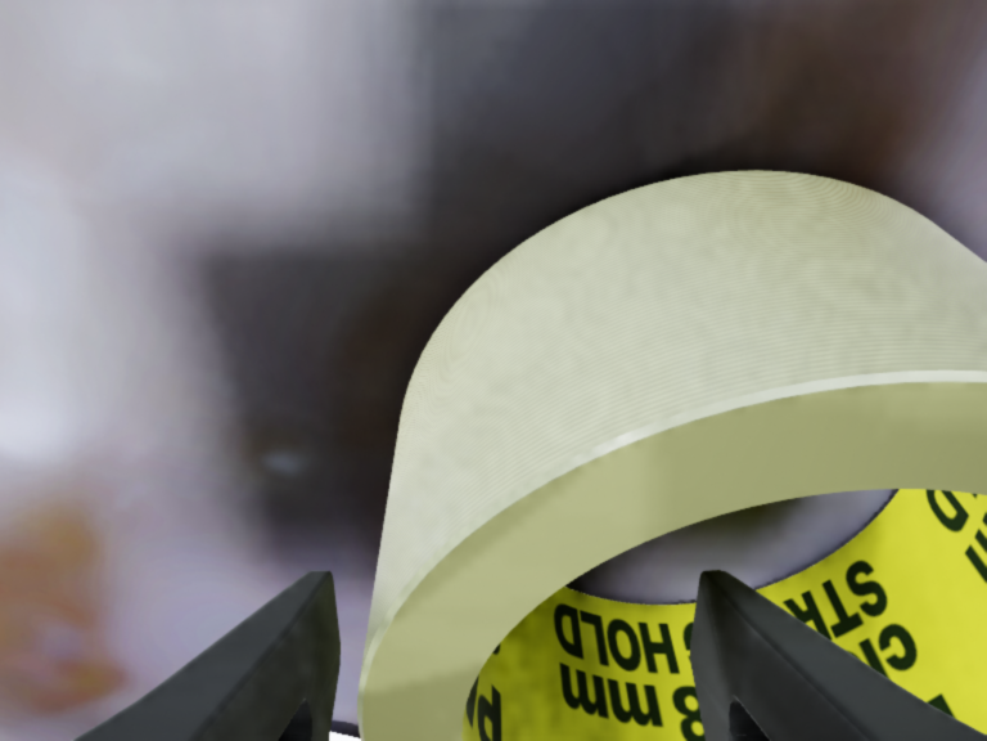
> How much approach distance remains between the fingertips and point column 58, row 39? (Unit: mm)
24
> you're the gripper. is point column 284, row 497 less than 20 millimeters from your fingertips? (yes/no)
No.
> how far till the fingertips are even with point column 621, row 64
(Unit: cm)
2.5
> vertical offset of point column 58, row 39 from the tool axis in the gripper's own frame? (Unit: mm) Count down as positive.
-66
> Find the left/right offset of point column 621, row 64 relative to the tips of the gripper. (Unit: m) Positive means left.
-0.013
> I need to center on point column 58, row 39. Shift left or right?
left
